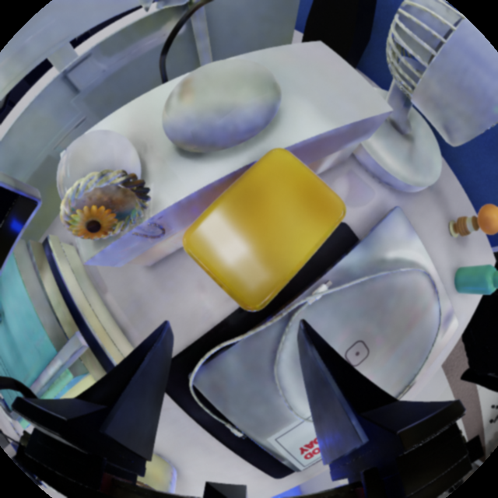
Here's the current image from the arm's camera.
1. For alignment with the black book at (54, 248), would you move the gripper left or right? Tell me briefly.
Pretty sure it's left.
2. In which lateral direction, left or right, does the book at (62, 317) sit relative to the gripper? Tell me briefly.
Looks like left.
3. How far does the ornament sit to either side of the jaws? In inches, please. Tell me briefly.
Close to 2.8 inches left.
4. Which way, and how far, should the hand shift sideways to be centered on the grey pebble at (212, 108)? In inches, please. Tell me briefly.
0.4 inches left, more or less.
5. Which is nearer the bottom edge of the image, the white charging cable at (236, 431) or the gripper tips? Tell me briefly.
The white charging cable at (236, 431) is closer to the bottom edge than the gripper tips.
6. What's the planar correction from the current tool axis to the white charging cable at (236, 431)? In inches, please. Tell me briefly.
Move the gripper 0.3 inches left and 8.7 inches down.
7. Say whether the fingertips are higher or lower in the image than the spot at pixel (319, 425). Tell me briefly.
The fingertips are higher in the image.
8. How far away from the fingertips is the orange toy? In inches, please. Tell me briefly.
approx 13.8 inches
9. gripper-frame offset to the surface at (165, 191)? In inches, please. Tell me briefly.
Go 1.8 inches left, 2.2 inches up and 2.4 inches forward.
